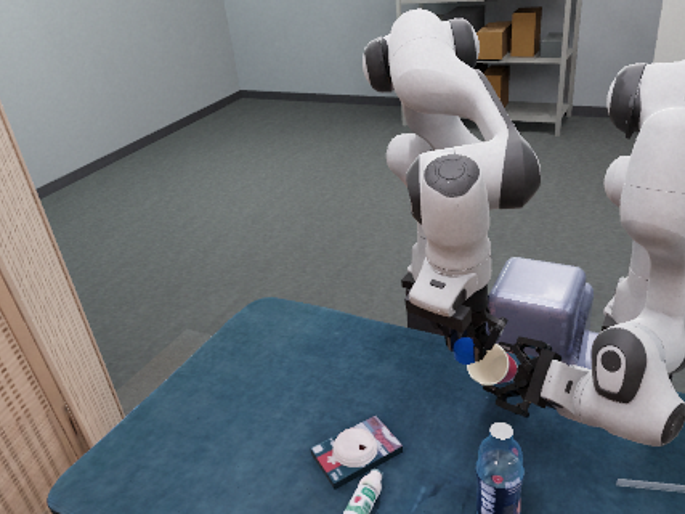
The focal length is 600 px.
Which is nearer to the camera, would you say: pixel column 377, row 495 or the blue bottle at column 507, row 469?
the blue bottle at column 507, row 469
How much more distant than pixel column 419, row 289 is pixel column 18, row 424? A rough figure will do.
approximately 44 cm
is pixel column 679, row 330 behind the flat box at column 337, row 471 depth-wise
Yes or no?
no
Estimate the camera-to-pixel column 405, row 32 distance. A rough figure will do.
approximately 98 cm
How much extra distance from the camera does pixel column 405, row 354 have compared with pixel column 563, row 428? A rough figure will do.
approximately 23 cm
